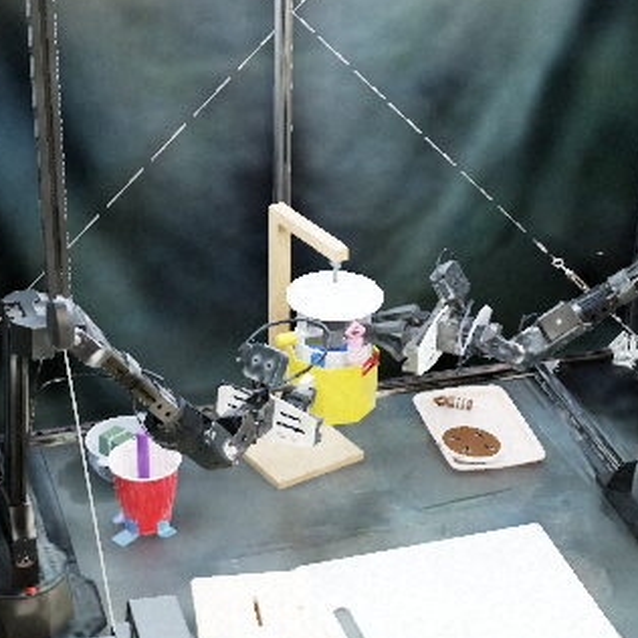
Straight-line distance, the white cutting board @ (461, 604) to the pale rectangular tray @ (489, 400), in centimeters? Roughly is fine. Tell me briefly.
Estimated: 53 centimeters.
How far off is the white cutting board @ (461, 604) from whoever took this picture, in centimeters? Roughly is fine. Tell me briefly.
238 centimeters or so.
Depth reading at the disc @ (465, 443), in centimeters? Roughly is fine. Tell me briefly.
Roughly 271 centimeters.
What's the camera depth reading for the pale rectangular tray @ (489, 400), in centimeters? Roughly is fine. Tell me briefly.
About 284 centimeters.
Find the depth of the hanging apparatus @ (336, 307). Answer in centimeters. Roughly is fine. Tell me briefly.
Somewhere near 245 centimeters.
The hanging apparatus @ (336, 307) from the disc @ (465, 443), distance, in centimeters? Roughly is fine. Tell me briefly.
~39 centimeters
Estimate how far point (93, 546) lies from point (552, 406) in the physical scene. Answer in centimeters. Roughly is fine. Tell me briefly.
approx 78 centimeters
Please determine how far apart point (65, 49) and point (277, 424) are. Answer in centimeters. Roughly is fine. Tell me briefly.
Somewhere around 58 centimeters.
